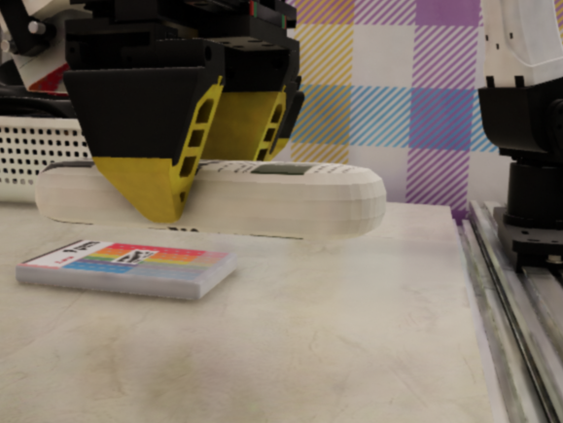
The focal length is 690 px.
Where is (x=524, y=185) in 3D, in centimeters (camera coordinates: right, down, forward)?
(23.1, -2.5, 66.1)

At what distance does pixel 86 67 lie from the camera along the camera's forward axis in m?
0.276

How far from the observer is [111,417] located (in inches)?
11.71

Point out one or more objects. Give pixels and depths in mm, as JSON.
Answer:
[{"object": "newsprint patterned case", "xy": [227, 203], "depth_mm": 285}, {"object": "white basket", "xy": [19, 191], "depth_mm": 831}]

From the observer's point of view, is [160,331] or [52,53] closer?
[52,53]

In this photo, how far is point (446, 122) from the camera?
1002 millimetres

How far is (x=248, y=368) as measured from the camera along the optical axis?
0.358m

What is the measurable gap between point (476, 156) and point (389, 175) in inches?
5.03

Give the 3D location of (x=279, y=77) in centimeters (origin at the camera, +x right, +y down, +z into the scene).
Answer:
(-0.1, -6.5, 33.7)

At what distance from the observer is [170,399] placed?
31.8cm

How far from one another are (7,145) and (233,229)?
0.612 metres

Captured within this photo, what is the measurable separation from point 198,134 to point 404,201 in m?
0.784

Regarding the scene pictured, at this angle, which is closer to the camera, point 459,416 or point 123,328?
point 459,416

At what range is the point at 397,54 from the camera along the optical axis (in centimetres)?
100.1

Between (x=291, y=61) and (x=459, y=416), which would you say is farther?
(x=291, y=61)

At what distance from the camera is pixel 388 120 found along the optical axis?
3.340ft

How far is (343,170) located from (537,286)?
0.320 metres

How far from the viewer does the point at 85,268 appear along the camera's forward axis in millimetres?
490
